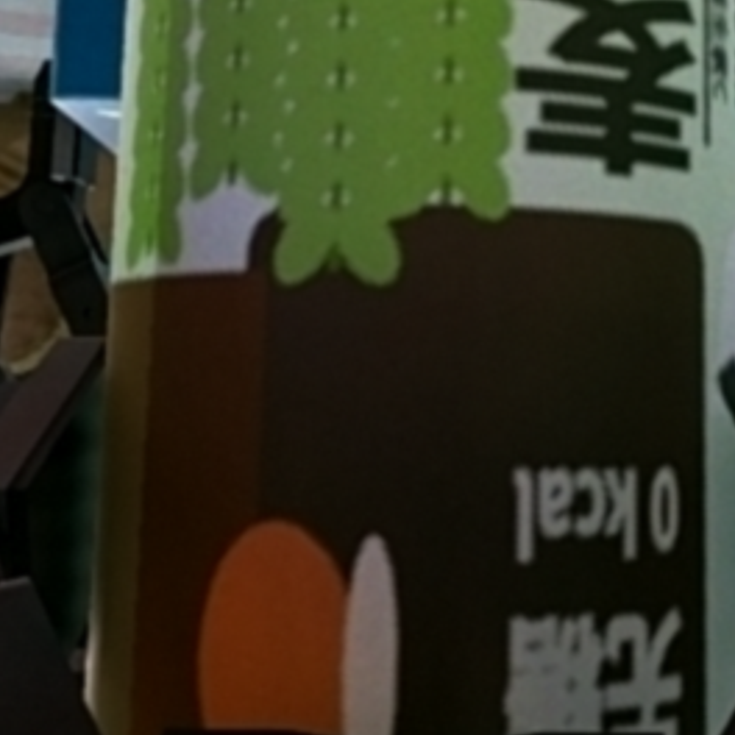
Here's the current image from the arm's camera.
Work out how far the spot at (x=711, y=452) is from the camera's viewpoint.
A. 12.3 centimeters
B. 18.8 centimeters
A
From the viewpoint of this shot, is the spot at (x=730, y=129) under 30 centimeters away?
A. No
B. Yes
B
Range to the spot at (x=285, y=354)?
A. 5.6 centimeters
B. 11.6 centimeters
B
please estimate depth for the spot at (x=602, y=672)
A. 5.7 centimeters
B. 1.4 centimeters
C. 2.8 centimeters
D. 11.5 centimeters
D
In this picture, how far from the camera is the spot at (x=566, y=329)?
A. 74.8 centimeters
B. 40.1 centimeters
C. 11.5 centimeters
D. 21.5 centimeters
C
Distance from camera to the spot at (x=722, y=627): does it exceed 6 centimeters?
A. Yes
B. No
A
